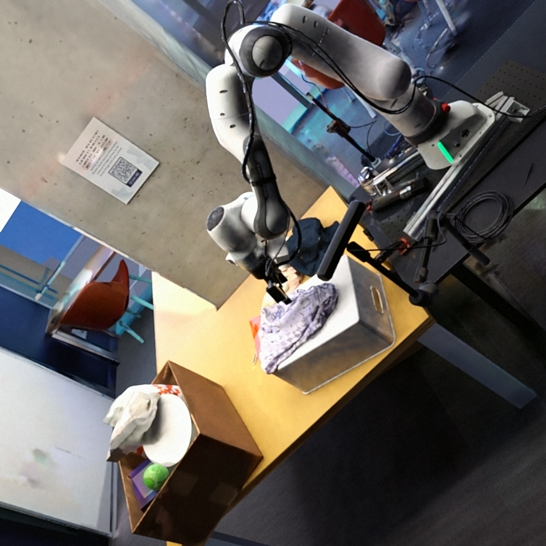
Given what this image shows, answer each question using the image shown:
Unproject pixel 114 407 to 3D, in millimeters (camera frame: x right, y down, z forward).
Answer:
(-581, 495, 1920)

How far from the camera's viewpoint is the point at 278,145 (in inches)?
82.36

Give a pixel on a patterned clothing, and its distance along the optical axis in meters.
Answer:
(290,326), 1.602 meters

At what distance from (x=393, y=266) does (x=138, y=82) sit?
1.086 m

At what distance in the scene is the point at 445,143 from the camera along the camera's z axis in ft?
4.693

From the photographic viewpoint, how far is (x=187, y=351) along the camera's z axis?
248.4 cm

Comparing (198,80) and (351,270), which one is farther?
(198,80)

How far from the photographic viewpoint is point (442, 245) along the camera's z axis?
1429 mm

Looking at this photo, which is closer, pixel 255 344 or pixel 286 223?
pixel 286 223

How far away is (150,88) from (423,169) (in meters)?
0.985

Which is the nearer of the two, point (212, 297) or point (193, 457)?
point (193, 457)

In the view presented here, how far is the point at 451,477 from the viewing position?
1.985 m

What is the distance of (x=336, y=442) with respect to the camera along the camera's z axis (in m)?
2.503

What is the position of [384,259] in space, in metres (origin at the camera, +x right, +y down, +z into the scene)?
(0.329, -0.040, 1.539)

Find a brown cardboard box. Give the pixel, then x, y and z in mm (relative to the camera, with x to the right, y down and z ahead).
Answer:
(210, 477), at (-197, 643, 1646)

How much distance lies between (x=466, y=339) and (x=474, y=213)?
98.2cm

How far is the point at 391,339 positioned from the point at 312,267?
0.550 meters

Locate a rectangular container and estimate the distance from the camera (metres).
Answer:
(347, 332), 1.481 metres

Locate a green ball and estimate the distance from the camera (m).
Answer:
[155,481], 1.619 m

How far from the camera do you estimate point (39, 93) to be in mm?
1780

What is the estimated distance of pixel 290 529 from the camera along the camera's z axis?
246.1 cm
